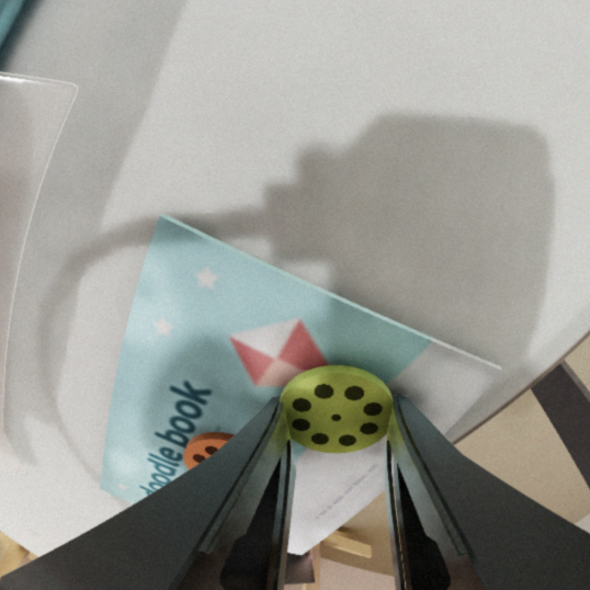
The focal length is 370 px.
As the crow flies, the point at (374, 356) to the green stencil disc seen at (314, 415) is 2.2 centimetres.
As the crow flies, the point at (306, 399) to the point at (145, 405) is 5.2 centimetres.
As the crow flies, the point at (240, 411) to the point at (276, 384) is 1.6 centimetres.
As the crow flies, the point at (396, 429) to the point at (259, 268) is 4.7 centimetres.
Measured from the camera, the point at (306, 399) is 9.1 centimetres away.
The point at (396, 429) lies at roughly 7.7 centimetres from the camera.
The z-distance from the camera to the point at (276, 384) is 9.6 centimetres.
